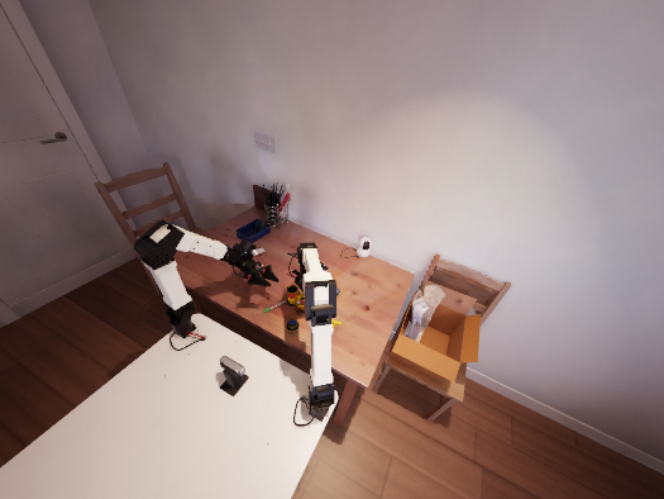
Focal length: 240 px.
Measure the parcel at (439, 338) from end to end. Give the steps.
Actual span ≈ 47.6 cm
Edge pixels: (426, 374), (457, 292)
Span in the image = √((457 − 426)² + (374 − 292)²) = 88 px
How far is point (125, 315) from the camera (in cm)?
174.0
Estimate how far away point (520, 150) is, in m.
0.946
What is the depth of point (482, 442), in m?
1.527
